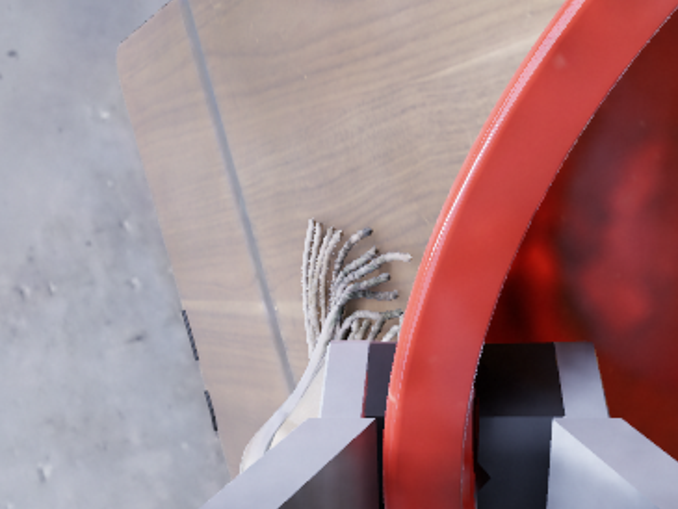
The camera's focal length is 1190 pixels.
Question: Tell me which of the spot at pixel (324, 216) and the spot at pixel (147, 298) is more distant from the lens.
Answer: the spot at pixel (147, 298)

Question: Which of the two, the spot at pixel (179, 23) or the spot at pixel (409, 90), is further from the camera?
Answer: the spot at pixel (179, 23)

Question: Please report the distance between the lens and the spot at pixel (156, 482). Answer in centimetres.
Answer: 101.8 cm

